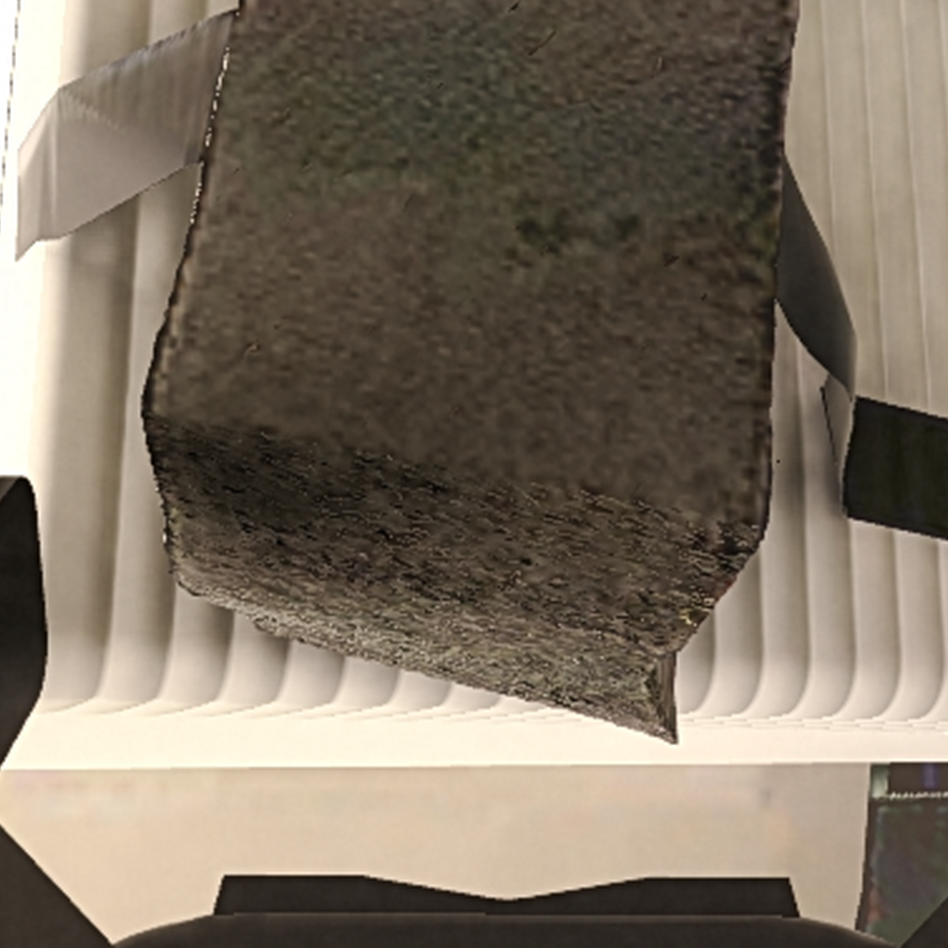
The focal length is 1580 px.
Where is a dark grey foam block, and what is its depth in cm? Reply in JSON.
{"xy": [350, 448], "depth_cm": 15.0}
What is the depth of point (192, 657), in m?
0.206
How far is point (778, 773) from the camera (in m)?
1.243
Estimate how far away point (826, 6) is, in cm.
26.4
